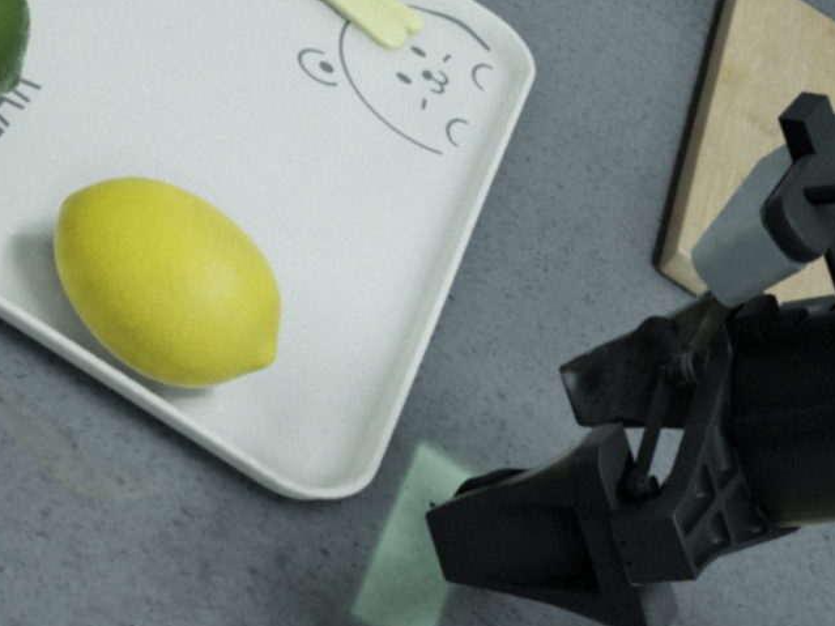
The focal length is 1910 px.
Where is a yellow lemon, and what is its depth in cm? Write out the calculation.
Position in the image: (167, 284)
Opposite edges: (75, 190), (256, 371)
Size in the image = √((256 − 75)² + (371 − 190)²) = 256 px
Actual size ≈ 8.8 cm
Distance from the camera = focal length × actual size ÷ size in the image = 1910 × 8.8 ÷ 256 = 65.7 cm
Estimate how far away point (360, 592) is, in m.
0.65
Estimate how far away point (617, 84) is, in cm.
99.2
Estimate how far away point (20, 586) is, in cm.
58.7
